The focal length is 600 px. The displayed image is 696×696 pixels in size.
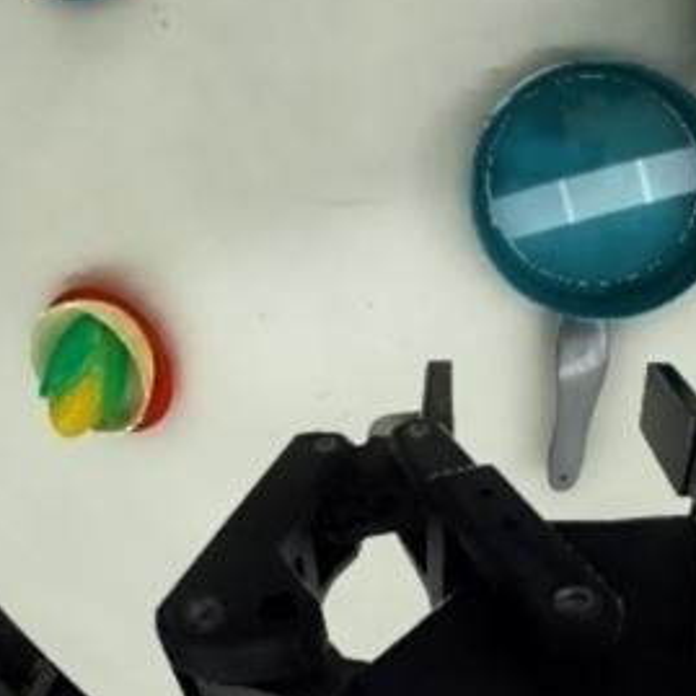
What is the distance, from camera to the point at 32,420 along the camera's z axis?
1.313 feet

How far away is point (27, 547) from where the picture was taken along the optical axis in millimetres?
485

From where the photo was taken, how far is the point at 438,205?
0.271m

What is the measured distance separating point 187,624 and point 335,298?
23.9 centimetres

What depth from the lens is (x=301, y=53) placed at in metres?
0.251

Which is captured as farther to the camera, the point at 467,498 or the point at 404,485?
the point at 404,485

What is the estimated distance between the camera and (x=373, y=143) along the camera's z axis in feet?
0.866

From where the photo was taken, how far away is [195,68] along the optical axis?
26.4 cm

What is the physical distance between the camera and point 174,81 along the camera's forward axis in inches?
10.58

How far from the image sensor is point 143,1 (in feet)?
0.827

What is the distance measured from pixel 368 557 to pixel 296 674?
33.0 centimetres

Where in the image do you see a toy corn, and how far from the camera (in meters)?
[81, 389], 0.304 meters

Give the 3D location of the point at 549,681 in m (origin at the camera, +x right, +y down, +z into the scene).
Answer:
(0.023, 0.041, 0.063)

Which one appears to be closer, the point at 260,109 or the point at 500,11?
the point at 500,11

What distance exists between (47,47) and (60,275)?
13.2 centimetres

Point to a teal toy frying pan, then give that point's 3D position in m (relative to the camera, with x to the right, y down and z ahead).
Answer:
(635, 184), at (0.127, -0.075, 0.243)

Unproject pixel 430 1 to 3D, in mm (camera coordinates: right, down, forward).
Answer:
(31, -149, 229)

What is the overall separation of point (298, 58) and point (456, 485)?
8.82 inches

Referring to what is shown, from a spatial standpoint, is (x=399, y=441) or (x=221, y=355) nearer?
(x=399, y=441)
